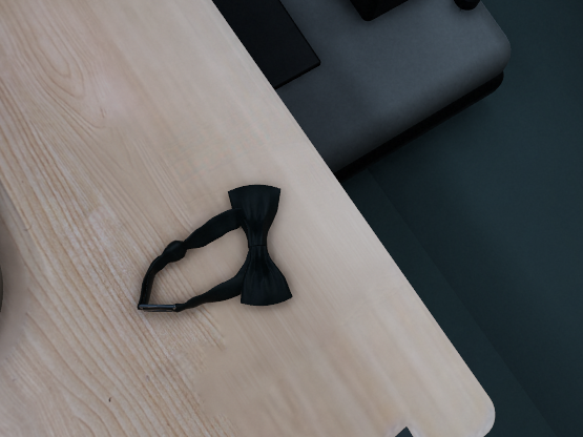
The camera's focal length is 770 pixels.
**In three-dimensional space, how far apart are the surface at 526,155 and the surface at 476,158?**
0.09 meters

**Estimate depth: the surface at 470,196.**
1.31 meters

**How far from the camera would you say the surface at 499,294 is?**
1.27 meters

